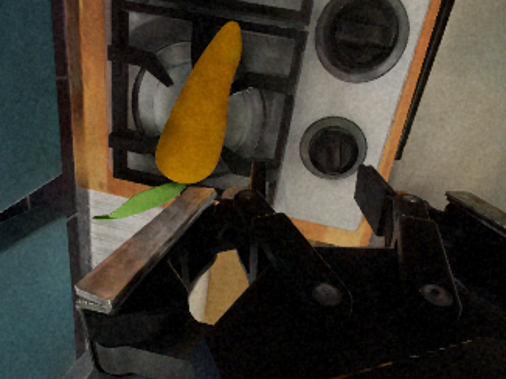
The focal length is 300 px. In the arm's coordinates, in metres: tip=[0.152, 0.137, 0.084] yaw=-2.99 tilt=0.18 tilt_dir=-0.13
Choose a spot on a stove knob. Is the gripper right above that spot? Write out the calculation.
Stove knob: pixel (323, 145)
Going straight down, the gripper lands at: (311, 149)
Offset right in the picture ≈ 0.009 m
Offset up in the picture ≈ 0.005 m
Picture right, in the arm's axes = (cos(yaw), sin(yaw)) = (cos(-2.99), sin(-2.99)) = (-0.989, -0.151)
Picture up, in the arm's axes = (-sin(yaw), cos(yaw)) = (0.151, -0.989)
Move = offset right × picture right + offset up × picture up = 0.009 × (-0.989, -0.151) + 0.005 × (0.151, -0.989) = (-0.008, -0.006) m
Target = tip + move = (0.152, 0.137) + (-0.008, -0.006) = (0.144, 0.131) m
Length of the move = √((-0.008)² + (-0.006)²) = 0.010 m
Lined up (within 0.02 m)? 0.010 < 0.02, so yes
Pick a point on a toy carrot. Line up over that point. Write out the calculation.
Toy carrot: pixel (190, 129)
Going straight down, the gripper lands at: (311, 149)
Offset right in the picture ≈ -0.074 m
Offset up in the picture ≈ 0.019 m
Picture right, in the arm's axes = (cos(yaw), sin(yaw)) = (cos(-2.99), sin(-2.99)) = (-0.989, -0.151)
Picture up, in the arm's axes = (-sin(yaw), cos(yaw)) = (0.151, -0.989)
Move = offset right × picture right + offset up × picture up = -0.074 × (-0.989, -0.151) + 0.019 × (0.151, -0.989) = (0.076, -0.008) m
Target = tip + move = (0.152, 0.137) + (0.076, -0.008) = (0.228, 0.129) m
Length of the move = √(0.076² + (-0.008)²) = 0.076 m
Already lined up (within 0.02 m)? 0.076 ≥ 0.02, so no
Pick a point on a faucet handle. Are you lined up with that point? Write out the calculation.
Faucet handle: pixel (84, 362)
Going straight down, the gripper lands at: (311, 149)
Offset right in the picture ≈ -0.166 m
Offset up in the picture ≈ -0.175 m
Picture right, in the arm's axes = (cos(yaw), sin(yaw)) = (cos(-2.99), sin(-2.99)) = (-0.989, -0.151)
Picture up, in the arm's axes = (-sin(yaw), cos(yaw)) = (0.151, -0.989)
Move = offset right × picture right + offset up × picture up = -0.166 × (-0.989, -0.151) + (-0.175) × (0.151, -0.989) = (0.138, 0.198) m
Target = tip + move = (0.152, 0.137) + (0.138, 0.198) = (0.290, 0.335) m
Length of the move = √(0.138² + 0.198²) = 0.241 m
Lined up (within 0.02 m)? 0.241 ≥ 0.02, so no
